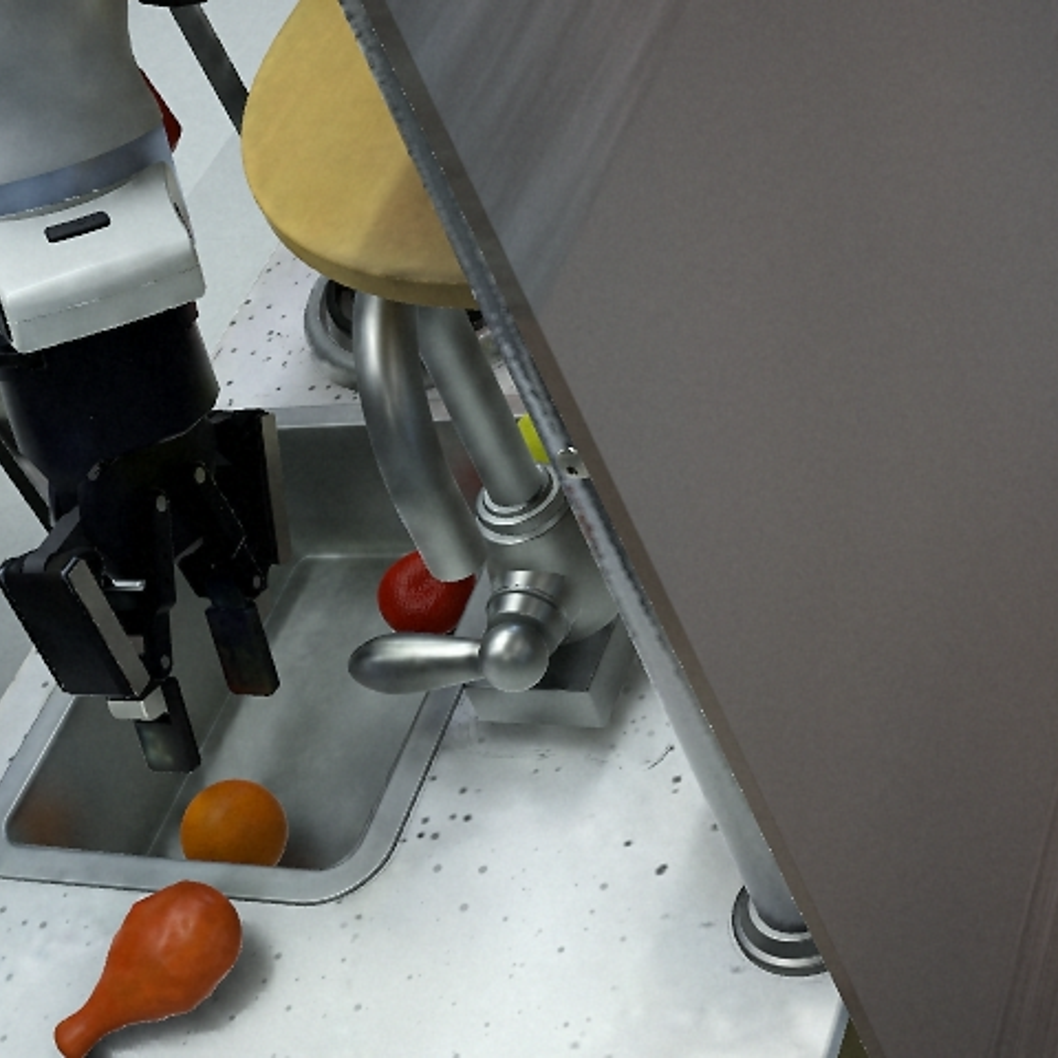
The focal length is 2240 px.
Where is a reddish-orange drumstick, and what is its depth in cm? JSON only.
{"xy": [162, 964], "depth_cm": 73.7}
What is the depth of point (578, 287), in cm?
50.0
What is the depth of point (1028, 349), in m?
0.788
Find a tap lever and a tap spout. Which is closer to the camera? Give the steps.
Tap lever: pixel (530, 622), depth ≈ 75.2 cm
Tap spout: pixel (404, 393), depth ≈ 64.0 cm
Compare the depths: 64.0 < 75.2
Answer: tap spout
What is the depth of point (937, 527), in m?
0.706
